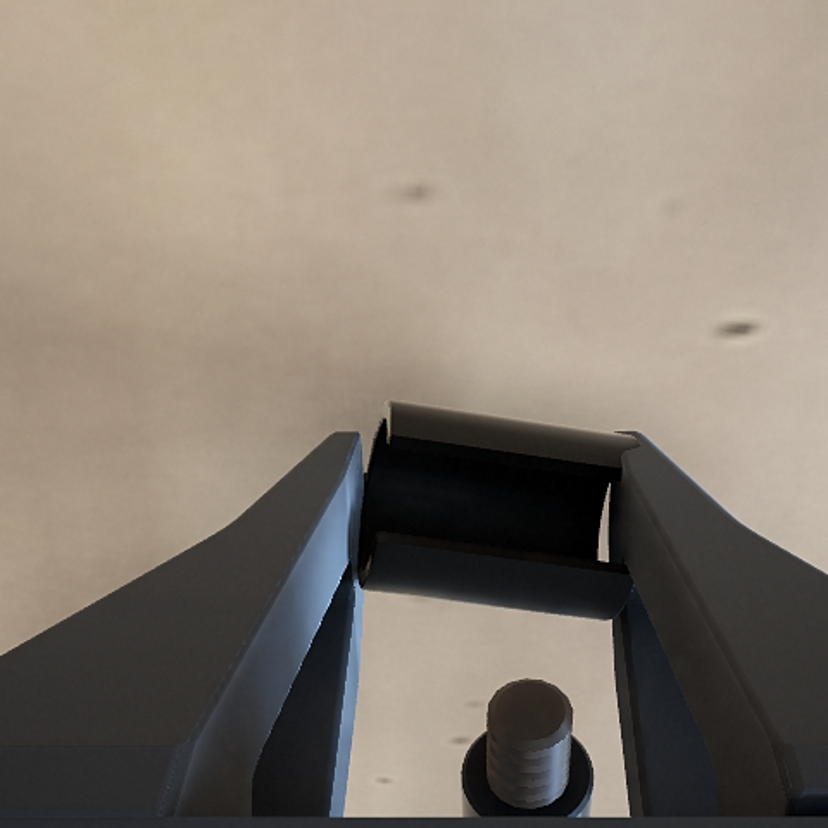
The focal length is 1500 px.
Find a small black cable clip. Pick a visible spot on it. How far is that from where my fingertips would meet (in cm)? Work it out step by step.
Where the fingertips would meet: at (487, 480), depth ≈ 16.0 cm
Small black cable clip: at (499, 499), depth ≈ 15.7 cm
Forward = object depth − fingertip depth = 15.7 − 16.0 = -0.3 cm
Right of the fingertips ≈ 0.1 cm
Down from the fingertips ≈ 0.2 cm
Distance = √(forward² + right² + down²) = √((-0.3)² + 0.1² + 0.2²) = 0.4 cm
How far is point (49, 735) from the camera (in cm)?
8.4
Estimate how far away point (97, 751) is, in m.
0.083
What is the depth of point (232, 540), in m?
0.119
